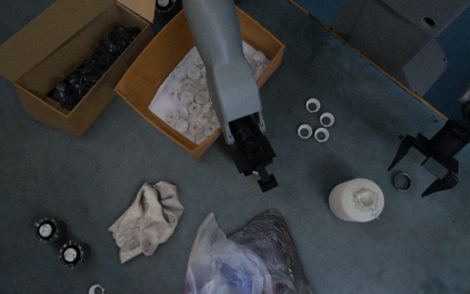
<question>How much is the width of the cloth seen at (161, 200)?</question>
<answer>~14.0 cm</answer>
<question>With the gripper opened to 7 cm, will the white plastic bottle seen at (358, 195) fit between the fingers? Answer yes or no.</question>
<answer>no</answer>
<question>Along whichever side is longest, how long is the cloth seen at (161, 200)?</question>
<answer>~24.6 cm</answer>
